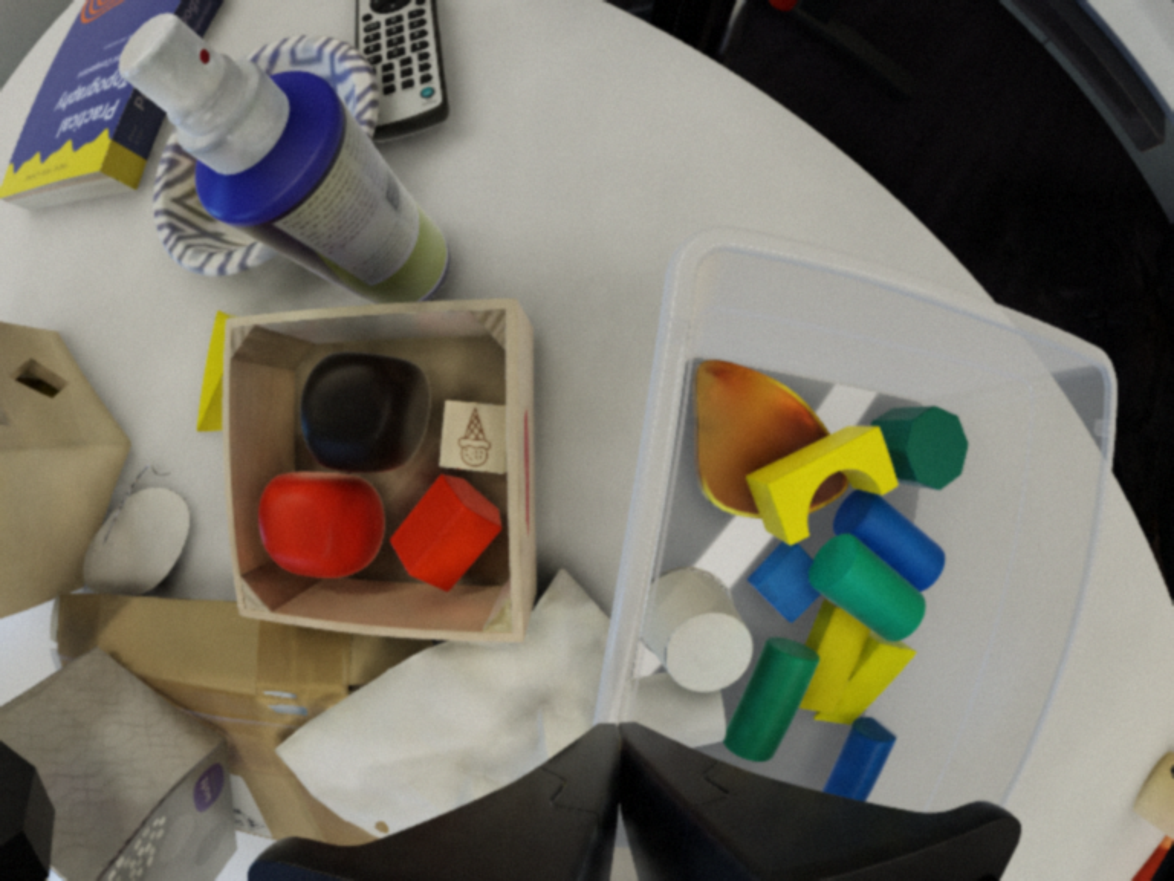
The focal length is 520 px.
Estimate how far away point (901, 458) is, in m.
0.21
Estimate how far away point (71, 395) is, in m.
0.22
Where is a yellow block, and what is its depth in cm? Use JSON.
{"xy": [775, 491], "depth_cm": 20.5}
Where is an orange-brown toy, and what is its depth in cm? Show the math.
Location: (757, 430)
Opposite edges: (697, 479), (778, 382)
Size in the image = √((778 − 697)² + (479 − 382)²) = 126 px
True size ≈ 6.0 cm
Distance = focal length × true size ÷ size in the image = 520 × 6.0 ÷ 126 = 24.8 cm
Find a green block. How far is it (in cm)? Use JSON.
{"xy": [873, 597], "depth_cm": 20.5}
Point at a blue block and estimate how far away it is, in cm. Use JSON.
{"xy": [789, 574], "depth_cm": 23.1}
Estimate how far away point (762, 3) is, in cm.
96.8
